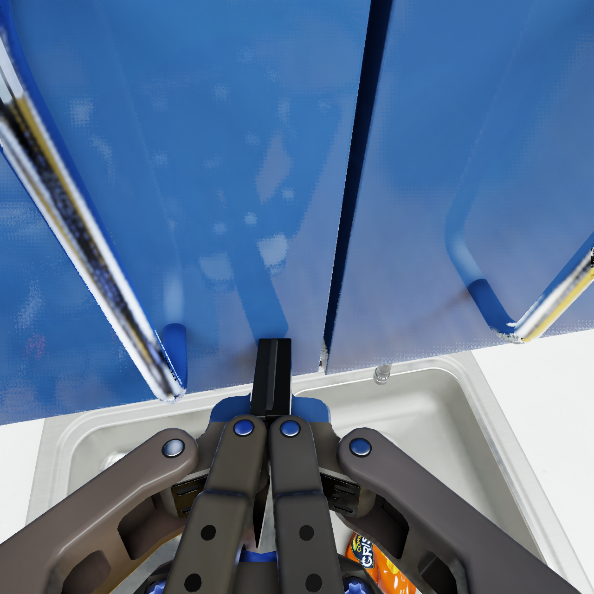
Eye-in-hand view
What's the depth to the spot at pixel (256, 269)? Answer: 118 mm
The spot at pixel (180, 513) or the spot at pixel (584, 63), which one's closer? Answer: the spot at pixel (584, 63)
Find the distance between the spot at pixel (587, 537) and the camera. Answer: 643 mm
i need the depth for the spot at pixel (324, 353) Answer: 178 mm
